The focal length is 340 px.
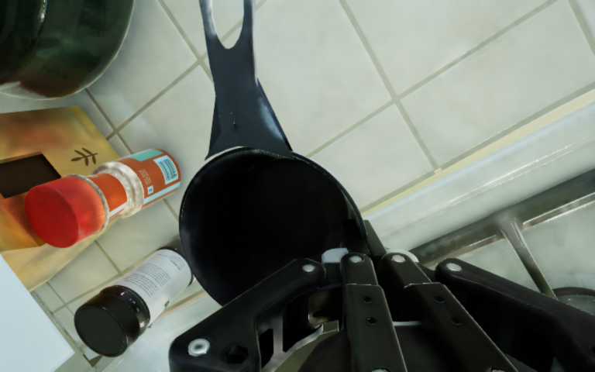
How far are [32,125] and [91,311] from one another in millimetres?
153

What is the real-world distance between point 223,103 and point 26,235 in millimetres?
174

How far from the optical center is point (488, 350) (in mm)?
79

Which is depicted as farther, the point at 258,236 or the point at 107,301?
the point at 107,301

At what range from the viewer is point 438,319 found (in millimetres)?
89

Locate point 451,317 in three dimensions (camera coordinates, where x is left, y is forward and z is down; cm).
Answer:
(-4.1, 9.0, 3.5)

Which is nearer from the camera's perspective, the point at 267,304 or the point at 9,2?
the point at 267,304

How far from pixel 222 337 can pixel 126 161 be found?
0.22 m

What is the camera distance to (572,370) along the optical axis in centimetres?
8.7

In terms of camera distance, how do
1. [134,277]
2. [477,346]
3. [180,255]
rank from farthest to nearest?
[180,255] > [134,277] > [477,346]

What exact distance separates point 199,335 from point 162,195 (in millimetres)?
221

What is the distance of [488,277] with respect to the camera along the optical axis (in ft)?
0.38

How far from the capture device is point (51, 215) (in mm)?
212

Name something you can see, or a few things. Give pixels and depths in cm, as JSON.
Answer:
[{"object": "burner grate", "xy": [510, 222], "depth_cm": 23.8}, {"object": "spice jar", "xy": [143, 292], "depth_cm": 25.9}, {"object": "black container", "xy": [297, 205], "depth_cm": 20.0}]

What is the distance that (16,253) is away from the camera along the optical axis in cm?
20.1

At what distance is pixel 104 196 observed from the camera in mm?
227

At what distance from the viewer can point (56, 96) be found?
0.27m

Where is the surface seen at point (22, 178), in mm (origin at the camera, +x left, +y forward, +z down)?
(198, 246, -5)
